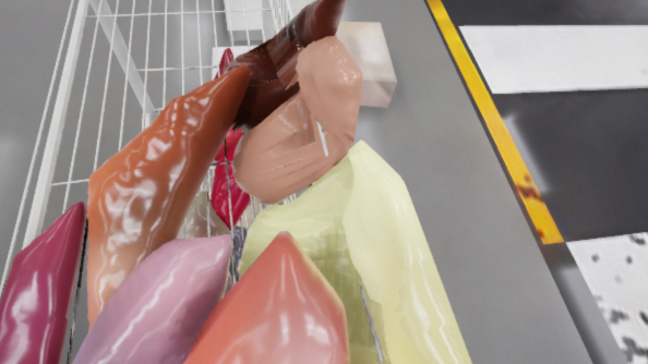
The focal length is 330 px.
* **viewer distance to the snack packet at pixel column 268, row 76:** 0.349 m.
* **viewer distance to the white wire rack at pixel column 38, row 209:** 0.291 m.
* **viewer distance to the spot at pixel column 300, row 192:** 1.355 m.
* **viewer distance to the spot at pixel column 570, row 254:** 1.343 m.
